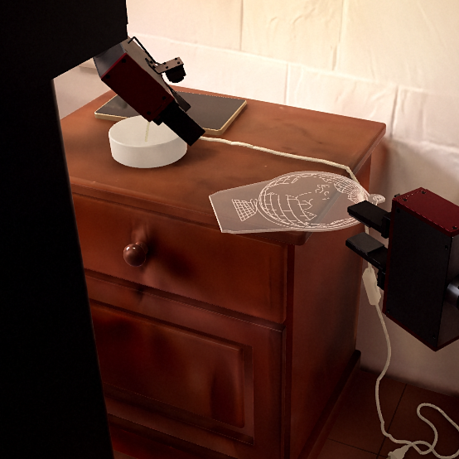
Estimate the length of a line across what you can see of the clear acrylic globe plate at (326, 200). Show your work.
Physical size ≈ 21.0 cm
Opposite edges: (211, 203), (384, 200)
Size in pixels = √((384 - 211)² + (203 - 200)²) = 173 px
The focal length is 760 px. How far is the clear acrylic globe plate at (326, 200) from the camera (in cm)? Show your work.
Distance = focal length · physical size / size in pixels = 760 · 21.0 / 173 = 92.3 cm
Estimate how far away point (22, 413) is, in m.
0.618
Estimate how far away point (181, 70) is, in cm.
99.1
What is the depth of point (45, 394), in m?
0.643
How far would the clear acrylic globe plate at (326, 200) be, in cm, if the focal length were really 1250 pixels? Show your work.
Distance = focal length · physical size / size in pixels = 1250 · 21.0 / 173 = 151.7 cm
